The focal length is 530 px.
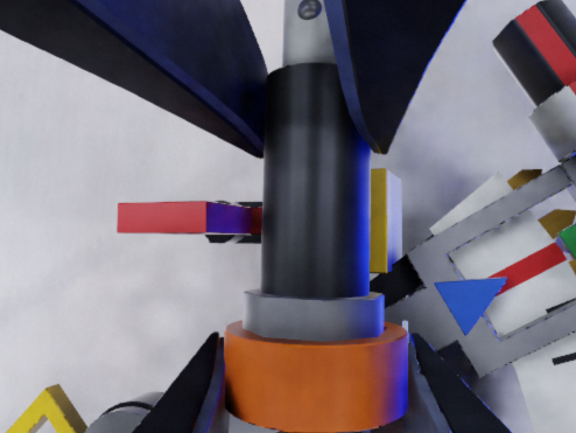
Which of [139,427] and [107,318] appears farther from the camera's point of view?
[107,318]

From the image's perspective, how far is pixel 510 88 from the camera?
0.146 metres

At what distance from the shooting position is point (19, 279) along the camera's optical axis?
204 millimetres

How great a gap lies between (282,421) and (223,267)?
0.096 metres

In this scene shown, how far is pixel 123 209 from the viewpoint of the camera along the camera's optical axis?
0.104 metres

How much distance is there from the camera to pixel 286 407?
0.081 m

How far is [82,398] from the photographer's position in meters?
0.191

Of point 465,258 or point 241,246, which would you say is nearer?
point 465,258

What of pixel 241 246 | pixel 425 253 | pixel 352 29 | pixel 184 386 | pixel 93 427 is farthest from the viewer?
pixel 241 246

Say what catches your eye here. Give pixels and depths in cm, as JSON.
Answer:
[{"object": "black cylinder", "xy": [309, 187], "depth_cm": 8.9}, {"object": "cap", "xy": [279, 385], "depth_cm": 8.2}]

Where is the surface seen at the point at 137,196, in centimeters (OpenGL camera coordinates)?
(-5.3, 0.7, -18.7)

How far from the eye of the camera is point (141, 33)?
68 mm

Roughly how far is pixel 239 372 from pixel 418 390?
2.9cm

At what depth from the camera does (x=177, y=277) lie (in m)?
0.180

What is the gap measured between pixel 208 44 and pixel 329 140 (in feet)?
0.082

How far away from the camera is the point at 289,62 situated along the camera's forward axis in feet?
0.314

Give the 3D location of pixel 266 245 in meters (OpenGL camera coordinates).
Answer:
(-0.004, -0.005, -0.094)

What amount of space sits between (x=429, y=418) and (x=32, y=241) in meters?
0.172
